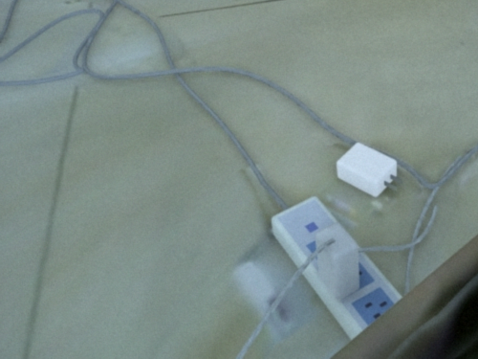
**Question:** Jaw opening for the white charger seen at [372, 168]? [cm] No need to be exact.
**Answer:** 6

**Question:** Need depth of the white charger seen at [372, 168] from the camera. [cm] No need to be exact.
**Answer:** 74

